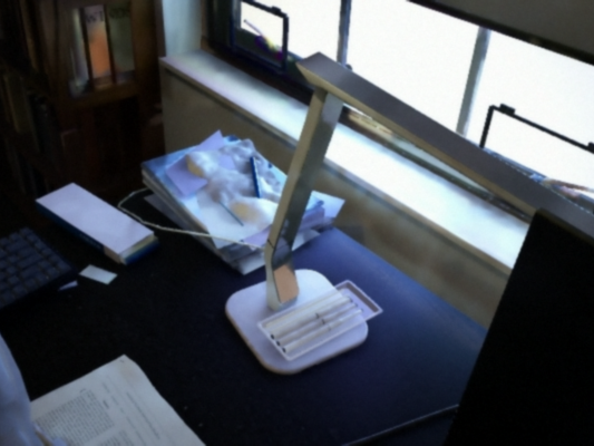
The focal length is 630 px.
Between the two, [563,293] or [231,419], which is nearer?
[563,293]

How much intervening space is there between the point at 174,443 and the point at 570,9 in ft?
2.593

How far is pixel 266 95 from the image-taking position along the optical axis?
1.510m

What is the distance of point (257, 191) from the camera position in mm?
1117

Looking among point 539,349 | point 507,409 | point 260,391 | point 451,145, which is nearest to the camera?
point 539,349

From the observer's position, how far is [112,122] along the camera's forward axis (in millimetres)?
1796

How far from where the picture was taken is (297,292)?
0.967 metres

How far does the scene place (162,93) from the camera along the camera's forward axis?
1.768m

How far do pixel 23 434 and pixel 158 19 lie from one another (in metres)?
1.316

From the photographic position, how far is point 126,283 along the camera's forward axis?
101.2 centimetres

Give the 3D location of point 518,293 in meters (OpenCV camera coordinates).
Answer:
(0.192, 0.061, 0.547)

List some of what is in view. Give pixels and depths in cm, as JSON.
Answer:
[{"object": "flat box", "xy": [90, 210], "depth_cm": 113.0}, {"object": "desk lamp", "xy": [264, 296], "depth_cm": 98.9}, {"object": "black cable", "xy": [425, 417], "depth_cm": 82.5}, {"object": "clear tray", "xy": [299, 313], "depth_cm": 95.6}]

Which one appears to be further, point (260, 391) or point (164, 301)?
point (164, 301)

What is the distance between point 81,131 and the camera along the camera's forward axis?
1.667m

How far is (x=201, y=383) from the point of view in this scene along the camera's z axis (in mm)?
859

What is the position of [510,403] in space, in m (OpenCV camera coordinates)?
(0.199, 0.167, 0.587)

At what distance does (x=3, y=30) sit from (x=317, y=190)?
1.150 metres

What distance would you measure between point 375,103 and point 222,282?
452 millimetres
